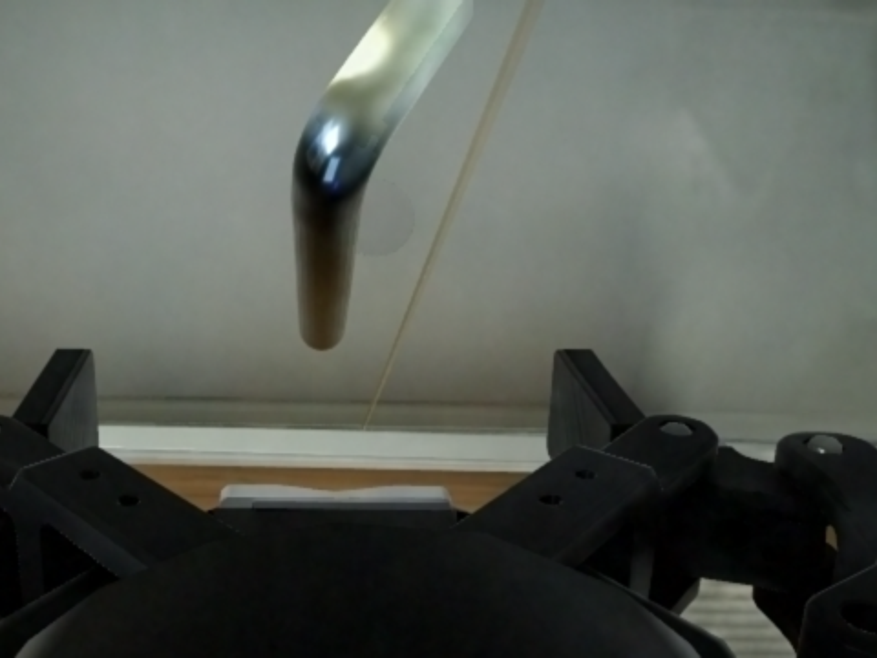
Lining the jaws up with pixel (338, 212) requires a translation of one centimetre to the right and two centimetres up.
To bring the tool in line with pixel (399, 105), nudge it right.
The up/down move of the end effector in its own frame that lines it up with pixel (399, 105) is five centimetres up.
